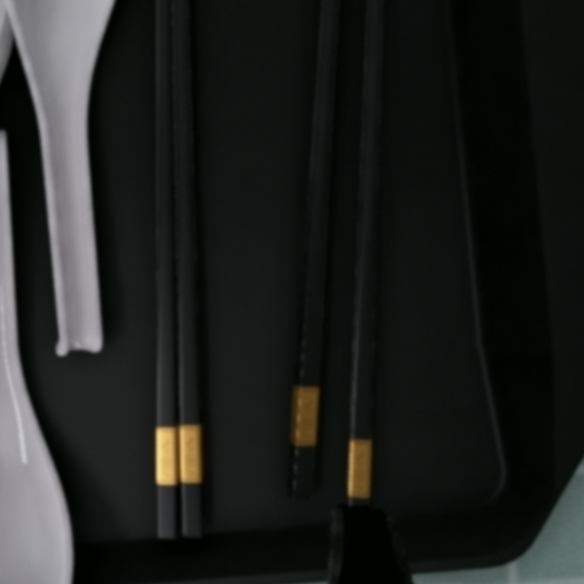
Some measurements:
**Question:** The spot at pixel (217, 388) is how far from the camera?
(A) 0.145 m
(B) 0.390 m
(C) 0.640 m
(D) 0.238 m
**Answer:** D

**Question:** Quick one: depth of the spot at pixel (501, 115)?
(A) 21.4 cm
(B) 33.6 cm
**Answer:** A

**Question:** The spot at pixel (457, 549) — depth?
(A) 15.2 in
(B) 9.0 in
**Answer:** B

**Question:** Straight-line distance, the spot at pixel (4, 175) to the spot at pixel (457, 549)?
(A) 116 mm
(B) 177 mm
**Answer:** B

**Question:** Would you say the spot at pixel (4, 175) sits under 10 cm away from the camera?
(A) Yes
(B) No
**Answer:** B

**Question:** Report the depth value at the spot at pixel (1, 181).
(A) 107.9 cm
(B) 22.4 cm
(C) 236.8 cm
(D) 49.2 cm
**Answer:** B

